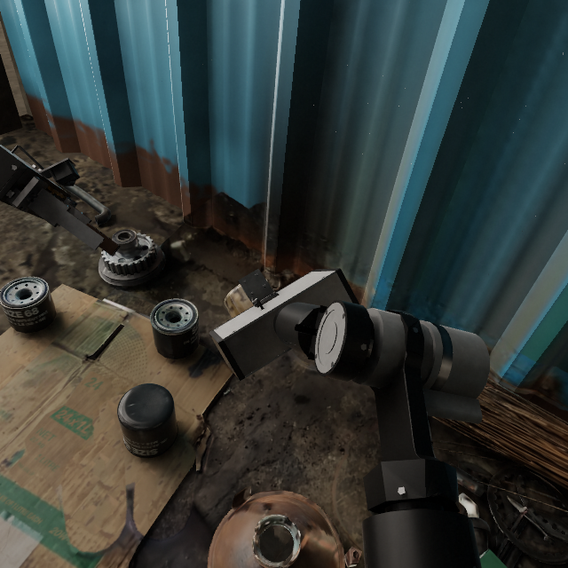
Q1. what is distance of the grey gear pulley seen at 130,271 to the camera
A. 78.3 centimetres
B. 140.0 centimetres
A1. A. 78.3 centimetres

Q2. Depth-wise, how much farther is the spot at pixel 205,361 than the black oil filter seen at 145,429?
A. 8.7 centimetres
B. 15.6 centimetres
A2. B. 15.6 centimetres

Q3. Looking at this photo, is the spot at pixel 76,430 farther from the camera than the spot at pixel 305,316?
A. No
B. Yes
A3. B. Yes

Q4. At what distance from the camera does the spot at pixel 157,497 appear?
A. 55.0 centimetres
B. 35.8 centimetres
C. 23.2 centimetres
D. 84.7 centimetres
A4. A. 55.0 centimetres

